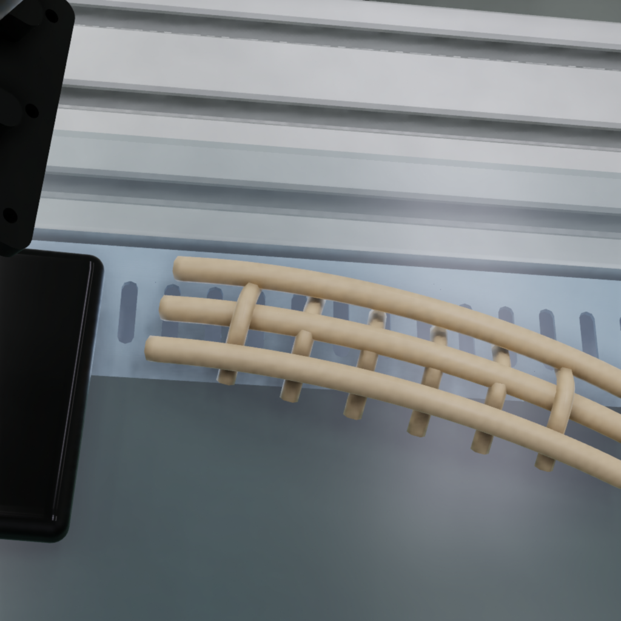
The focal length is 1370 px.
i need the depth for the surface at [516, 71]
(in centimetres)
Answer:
~40.3cm.
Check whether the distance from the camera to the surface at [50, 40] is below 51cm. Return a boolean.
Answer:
True
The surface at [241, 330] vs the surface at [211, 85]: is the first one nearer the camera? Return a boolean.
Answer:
True
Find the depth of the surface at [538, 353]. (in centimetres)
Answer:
~33.6cm.
